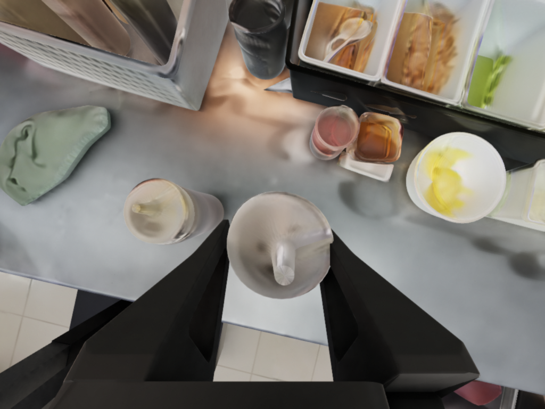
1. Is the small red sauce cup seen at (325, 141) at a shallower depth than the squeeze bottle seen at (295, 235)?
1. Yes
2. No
2
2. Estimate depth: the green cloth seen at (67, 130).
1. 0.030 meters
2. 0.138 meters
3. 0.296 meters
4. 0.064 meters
3
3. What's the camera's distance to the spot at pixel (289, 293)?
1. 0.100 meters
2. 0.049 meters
1
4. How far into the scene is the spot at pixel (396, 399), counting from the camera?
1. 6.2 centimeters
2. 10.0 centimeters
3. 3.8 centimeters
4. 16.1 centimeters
1
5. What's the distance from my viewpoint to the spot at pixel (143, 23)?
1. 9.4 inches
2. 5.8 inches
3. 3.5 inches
1
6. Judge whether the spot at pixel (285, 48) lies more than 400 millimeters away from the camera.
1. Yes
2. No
2
